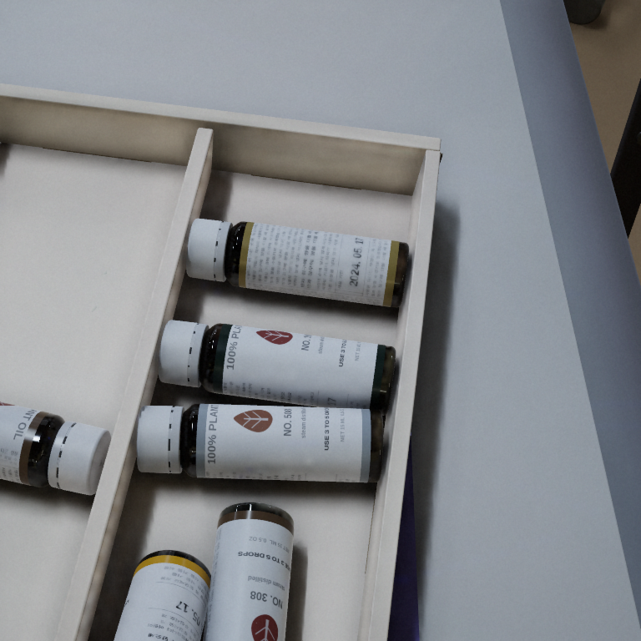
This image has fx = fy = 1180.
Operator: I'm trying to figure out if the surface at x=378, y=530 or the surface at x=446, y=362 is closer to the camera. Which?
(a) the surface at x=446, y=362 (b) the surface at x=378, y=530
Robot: b
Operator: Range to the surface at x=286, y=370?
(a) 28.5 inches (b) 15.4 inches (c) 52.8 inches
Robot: b
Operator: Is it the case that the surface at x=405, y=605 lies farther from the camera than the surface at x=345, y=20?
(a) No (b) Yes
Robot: a
